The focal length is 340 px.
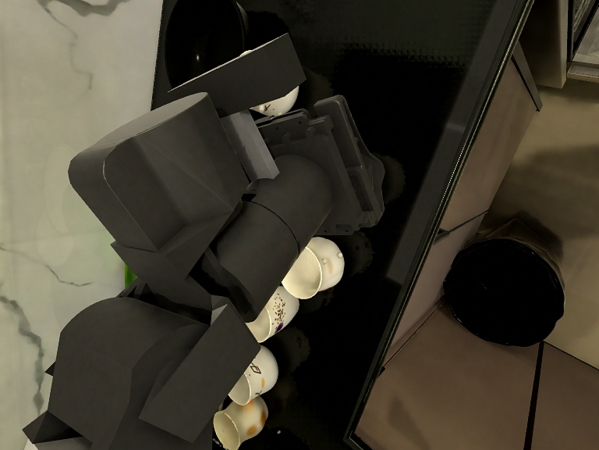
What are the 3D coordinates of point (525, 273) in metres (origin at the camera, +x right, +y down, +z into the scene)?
(0.686, 0.148, 1.046)

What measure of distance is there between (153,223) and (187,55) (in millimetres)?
488

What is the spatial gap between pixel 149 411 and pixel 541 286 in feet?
3.90

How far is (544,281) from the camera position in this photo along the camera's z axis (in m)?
1.02

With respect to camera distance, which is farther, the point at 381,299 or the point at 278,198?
the point at 381,299

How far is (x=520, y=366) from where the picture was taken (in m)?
0.86

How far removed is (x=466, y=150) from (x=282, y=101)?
0.718ft

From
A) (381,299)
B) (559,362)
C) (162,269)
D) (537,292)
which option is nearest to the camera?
(162,269)

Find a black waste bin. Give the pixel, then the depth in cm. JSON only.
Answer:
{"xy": [522, 267], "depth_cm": 104.9}

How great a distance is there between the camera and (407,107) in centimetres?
37.0

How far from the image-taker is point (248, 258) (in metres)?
0.18

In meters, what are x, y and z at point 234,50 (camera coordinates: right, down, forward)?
(-0.096, -0.258, 0.509)

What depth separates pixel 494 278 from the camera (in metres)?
1.10

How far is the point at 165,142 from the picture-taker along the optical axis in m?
0.14

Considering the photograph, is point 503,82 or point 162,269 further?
point 503,82

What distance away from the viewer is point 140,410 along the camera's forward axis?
0.429 feet

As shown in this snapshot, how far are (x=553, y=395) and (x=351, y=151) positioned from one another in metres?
0.88

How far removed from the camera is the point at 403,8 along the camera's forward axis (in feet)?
1.18
